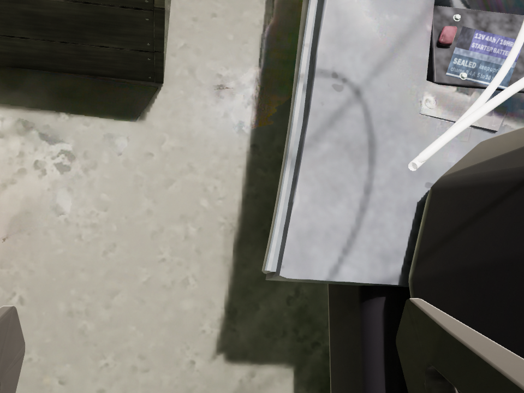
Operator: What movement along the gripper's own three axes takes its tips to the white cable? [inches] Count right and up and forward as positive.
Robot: (4.5, 0.9, 3.8)
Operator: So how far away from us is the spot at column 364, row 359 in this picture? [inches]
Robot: 19.2
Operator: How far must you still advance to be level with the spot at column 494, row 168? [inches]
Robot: 9.8
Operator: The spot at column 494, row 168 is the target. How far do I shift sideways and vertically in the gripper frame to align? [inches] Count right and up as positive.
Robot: (8.7, -3.3)
